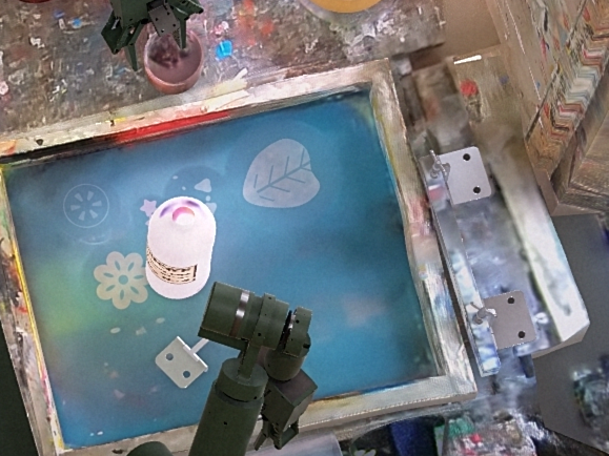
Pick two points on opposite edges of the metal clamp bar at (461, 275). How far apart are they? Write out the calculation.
Actual span ≈ 29.8 cm
Edges: (425, 156), (492, 374)
Apparent span = √((492 − 425)² + (374 − 156)²) = 228 px
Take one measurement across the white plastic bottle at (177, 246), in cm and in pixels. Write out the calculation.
Actual span ≈ 8.0 cm
Edges: (147, 243), (211, 251)
Apparent span = √((211 − 147)² + (251 − 243)²) = 64 px
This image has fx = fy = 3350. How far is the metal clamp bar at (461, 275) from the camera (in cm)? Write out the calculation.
Distance = focal length × actual span / apparent span = 3350 × 29.8 / 228 = 437.9 cm
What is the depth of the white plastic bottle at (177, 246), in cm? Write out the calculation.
Distance = focal length × actual span / apparent span = 3350 × 8.0 / 64 = 418.8 cm
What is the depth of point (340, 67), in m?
4.37
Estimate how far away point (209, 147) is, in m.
4.37
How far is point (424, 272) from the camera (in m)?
4.29
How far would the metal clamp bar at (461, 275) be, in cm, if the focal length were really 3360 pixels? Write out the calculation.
Distance = focal length × actual span / apparent span = 3360 × 29.8 / 228 = 439.2 cm
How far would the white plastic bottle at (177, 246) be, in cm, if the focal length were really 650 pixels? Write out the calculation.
Distance = focal length × actual span / apparent span = 650 × 8.0 / 64 = 81.2 cm
